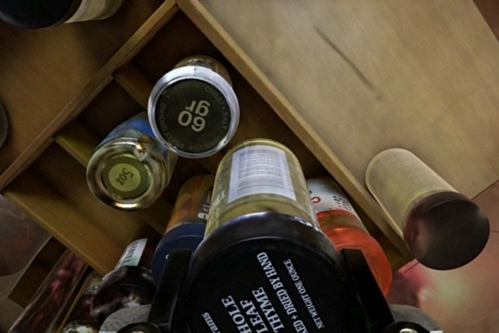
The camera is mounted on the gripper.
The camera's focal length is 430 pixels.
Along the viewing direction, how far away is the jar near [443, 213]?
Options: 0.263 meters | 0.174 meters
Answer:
0.263 meters
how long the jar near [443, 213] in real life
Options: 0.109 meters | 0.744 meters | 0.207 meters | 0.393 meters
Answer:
0.109 meters
